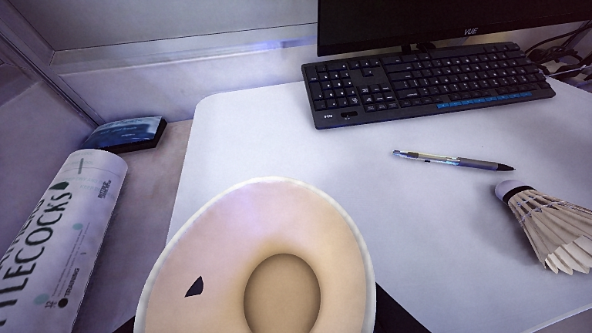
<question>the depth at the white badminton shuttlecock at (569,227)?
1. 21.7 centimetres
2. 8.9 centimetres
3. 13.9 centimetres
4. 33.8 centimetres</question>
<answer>3</answer>
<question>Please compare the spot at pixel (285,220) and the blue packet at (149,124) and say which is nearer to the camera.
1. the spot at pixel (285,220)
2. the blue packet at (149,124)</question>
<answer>1</answer>
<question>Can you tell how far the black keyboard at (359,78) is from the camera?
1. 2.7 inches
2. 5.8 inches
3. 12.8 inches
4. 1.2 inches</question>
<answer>3</answer>
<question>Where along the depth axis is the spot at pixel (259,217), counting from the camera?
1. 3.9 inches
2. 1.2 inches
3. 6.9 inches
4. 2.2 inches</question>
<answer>1</answer>
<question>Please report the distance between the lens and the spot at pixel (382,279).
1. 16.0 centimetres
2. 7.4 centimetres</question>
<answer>1</answer>
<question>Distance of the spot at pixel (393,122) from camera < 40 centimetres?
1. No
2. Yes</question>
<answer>2</answer>
